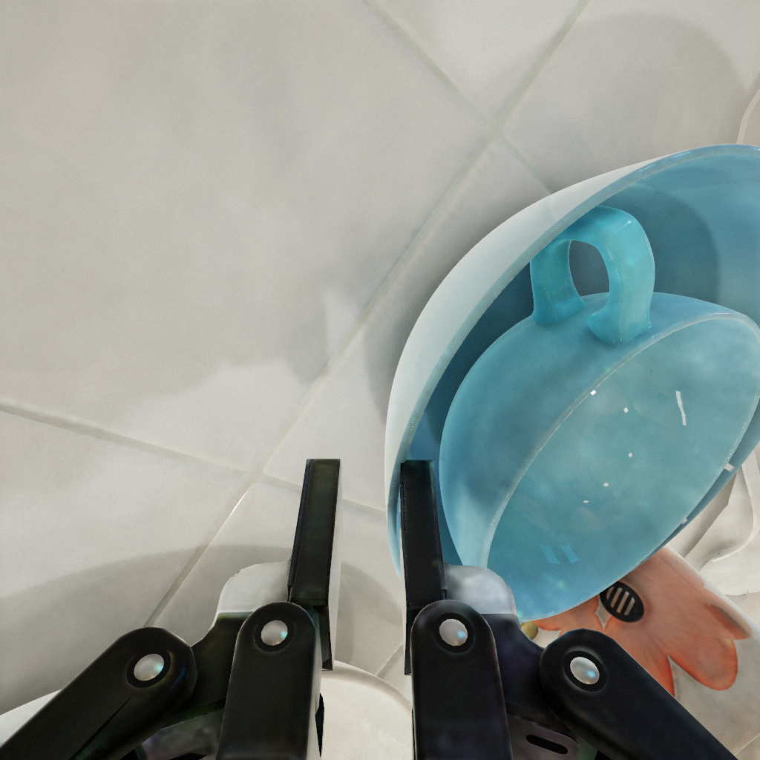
1. On which side, left or right, of the fingers is the blue container at (627, 411)? Use a full sentence.
To center on the blue container at (627, 411), the arm must translate right.
2. How far does the hand need to go straight ahead to be even with the point at (219, 537)? Use a full sentence.
Along the tool axis, the point at (219, 537) sits beyond the tool tip by 0.9 in.
3. Still short of the blue container at (627, 411) after the jaws advance 4 in straight ahead?
no
4. Relative to the gripper, is the point at (513, 79) on the left?
no
5. What's the depth to the point at (513, 79)? Use a full sentence.
In camera coordinates, the point at (513, 79) has a depth of 6.1 in.
6. distance from fingertips to the point at (375, 333)? Use a full sentence.
The Euclidean distance from the gripper fingertips to the point at (375, 333) is 1.9 in.
7. lateral offset of the point at (219, 537) from the gripper fingers? Use a full sentence.
In the left-right direction, the point at (219, 537) is displaced from the claw by 1.7 in to the left.
